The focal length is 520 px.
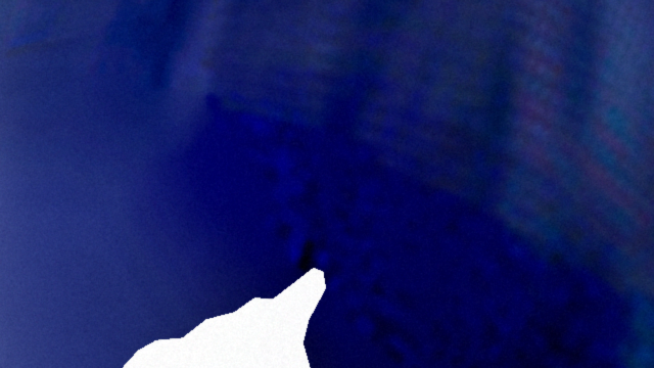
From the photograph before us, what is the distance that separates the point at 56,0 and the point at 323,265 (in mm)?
156

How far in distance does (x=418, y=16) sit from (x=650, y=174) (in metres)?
0.085

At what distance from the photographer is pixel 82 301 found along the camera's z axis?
213 millimetres

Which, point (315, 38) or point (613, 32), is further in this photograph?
point (315, 38)

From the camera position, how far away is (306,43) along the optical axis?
0.569ft

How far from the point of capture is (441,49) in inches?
6.26

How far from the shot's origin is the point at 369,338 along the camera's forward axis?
0.610ft

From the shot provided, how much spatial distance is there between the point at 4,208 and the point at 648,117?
246 millimetres

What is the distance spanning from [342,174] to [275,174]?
25 mm

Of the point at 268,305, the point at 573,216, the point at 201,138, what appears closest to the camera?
the point at 268,305

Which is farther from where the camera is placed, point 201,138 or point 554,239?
point 201,138

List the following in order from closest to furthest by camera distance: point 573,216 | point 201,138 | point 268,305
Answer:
point 268,305, point 573,216, point 201,138

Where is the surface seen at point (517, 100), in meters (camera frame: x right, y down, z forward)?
(0.058, -0.025, 0.158)

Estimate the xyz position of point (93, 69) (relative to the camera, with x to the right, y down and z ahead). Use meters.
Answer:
(-0.092, -0.045, 0.205)

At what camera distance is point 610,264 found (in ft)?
0.536

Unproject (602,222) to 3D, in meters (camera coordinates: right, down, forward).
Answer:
(0.086, 0.012, 0.161)

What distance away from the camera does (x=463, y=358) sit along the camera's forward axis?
18.0cm

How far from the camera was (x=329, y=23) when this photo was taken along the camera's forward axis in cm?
16.9

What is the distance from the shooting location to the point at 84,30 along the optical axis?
0.681 feet

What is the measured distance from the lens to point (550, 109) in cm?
15.7
